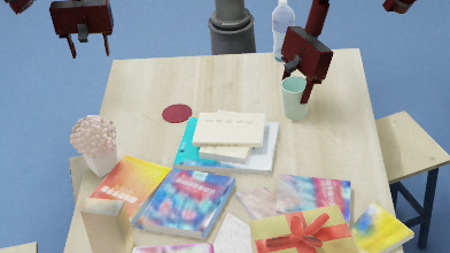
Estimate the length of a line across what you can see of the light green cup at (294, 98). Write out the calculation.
Actual span ~ 12.2 cm
Edges: (293, 76), (295, 119)
Span in the image = sqrt((295 - 293)**2 + (119 - 76)**2) = 43 px
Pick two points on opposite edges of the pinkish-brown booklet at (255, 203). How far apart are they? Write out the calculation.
Actual span ~ 8.7 cm
Edges: (242, 206), (276, 199)
Span in the image = sqrt((276 - 242)**2 + (206 - 199)**2) = 35 px
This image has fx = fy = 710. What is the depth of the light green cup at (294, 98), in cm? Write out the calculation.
Depth = focal length * actual span / span in the image = 710 * 12.2 / 43 = 201.4 cm
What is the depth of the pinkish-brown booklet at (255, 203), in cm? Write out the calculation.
Depth = focal length * actual span / span in the image = 710 * 8.7 / 35 = 176.5 cm
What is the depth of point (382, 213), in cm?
169.6
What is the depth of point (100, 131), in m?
1.787
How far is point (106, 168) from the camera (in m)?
1.874
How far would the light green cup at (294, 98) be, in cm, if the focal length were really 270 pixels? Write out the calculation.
Depth = focal length * actual span / span in the image = 270 * 12.2 / 43 = 76.6 cm
